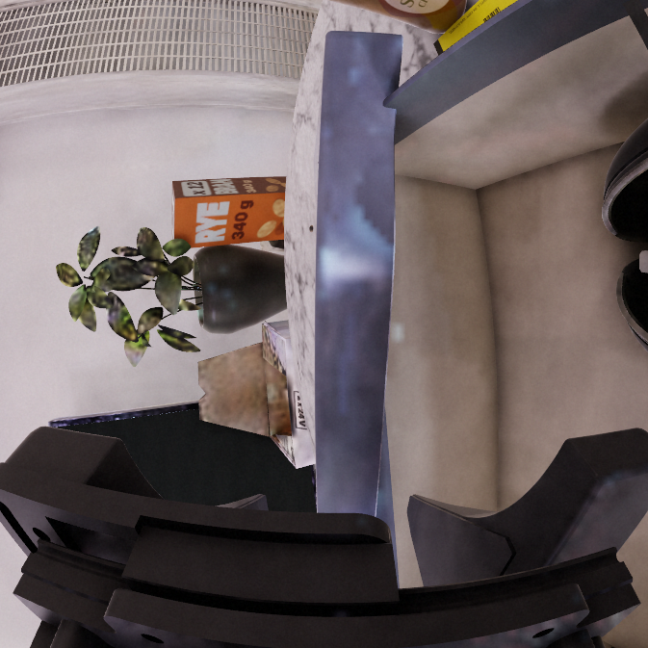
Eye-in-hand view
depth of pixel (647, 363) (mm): 134
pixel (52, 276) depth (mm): 825
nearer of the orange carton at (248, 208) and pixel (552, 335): pixel (552, 335)
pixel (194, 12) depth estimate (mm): 822
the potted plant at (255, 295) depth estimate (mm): 672
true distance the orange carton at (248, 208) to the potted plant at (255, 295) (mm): 156
